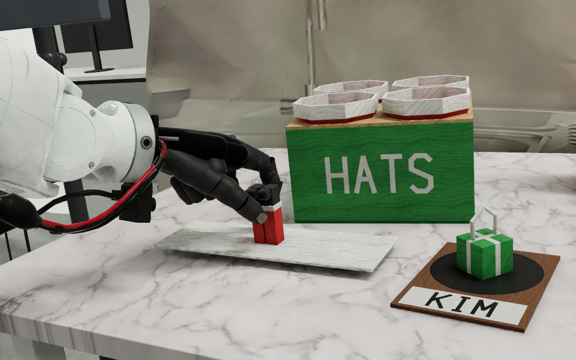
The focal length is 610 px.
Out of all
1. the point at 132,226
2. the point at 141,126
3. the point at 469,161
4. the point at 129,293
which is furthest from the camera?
the point at 132,226

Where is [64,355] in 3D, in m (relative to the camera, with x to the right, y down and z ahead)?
(-0.271, 0.213, 0.739)

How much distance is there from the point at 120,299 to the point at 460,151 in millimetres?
413

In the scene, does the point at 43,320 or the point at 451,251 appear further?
the point at 451,251

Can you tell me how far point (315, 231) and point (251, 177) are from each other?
341 millimetres

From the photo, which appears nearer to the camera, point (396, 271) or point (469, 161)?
point (396, 271)

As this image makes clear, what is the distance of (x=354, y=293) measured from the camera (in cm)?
58.6

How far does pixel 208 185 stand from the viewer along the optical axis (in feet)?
2.096

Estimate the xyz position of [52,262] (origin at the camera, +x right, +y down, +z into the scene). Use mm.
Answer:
(-289, 101, 746)

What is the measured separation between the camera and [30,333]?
0.611 m

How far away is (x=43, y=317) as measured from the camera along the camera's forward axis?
23.73 inches

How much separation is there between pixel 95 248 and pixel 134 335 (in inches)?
10.09

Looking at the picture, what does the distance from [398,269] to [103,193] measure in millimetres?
307

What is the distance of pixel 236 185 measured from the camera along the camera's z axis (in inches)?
25.45

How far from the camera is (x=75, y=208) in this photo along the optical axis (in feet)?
3.730

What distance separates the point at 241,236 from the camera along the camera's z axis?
2.393ft

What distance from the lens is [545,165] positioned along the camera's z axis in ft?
3.082
